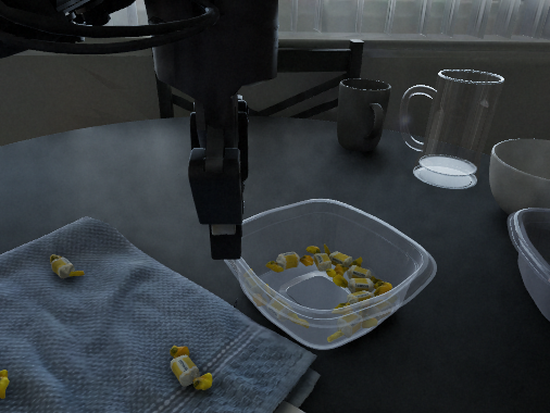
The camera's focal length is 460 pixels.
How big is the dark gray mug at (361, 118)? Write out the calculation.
Physical span ≈ 13.2 cm
Endpoints: (359, 150), (365, 79)
Span in pixels = sqrt((365 - 359)^2 + (150 - 79)^2) = 71 px
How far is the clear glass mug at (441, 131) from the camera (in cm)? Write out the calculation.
Physical span ≈ 17.4 cm
Endpoints: (428, 183), (458, 69)
Span in pixels = sqrt((458 - 428)^2 + (183 - 69)^2) = 118 px
Depth = focal length * physical span / span in pixels = 460 * 17.4 / 118 = 67.8 cm
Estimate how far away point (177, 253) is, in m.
0.507
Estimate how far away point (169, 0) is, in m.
0.230
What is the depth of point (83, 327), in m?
0.389
